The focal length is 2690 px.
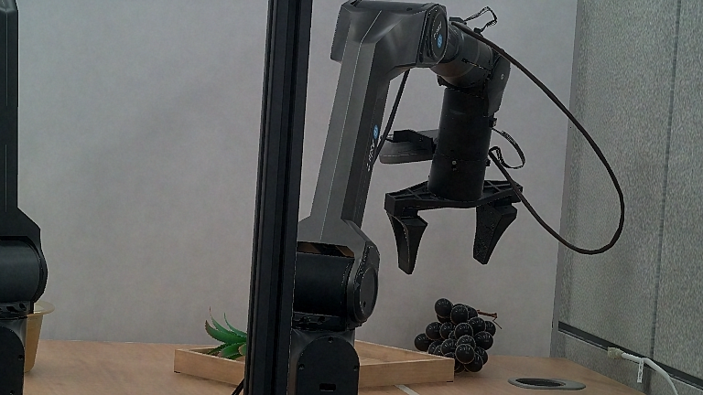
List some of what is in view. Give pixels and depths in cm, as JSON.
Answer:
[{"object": "wooden tray", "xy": [411, 364], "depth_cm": 283.0}, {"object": "black grapes", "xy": [460, 325], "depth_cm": 295.1}]

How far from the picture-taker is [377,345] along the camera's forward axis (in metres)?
2.948

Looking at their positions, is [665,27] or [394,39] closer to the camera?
[394,39]

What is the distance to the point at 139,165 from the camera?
9.879 feet

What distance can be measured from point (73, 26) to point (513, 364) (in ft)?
2.062

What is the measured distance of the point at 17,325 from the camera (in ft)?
7.916

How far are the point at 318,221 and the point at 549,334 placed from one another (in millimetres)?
709

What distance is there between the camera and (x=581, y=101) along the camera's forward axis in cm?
314.5

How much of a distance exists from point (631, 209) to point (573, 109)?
0.201 metres

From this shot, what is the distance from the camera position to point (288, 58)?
2.154m

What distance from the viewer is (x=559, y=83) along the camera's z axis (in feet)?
10.227

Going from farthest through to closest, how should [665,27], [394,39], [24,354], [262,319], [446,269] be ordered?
[446,269]
[665,27]
[394,39]
[24,354]
[262,319]

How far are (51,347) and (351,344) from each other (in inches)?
22.73

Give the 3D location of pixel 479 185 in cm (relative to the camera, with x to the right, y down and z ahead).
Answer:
(13.7, -1.3, 289.2)

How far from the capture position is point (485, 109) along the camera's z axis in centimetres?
285.0

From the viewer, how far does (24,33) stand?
2.965 m

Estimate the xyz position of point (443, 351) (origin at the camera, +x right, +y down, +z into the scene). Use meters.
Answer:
(0.101, 0.170, 2.955)

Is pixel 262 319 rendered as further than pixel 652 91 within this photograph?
No
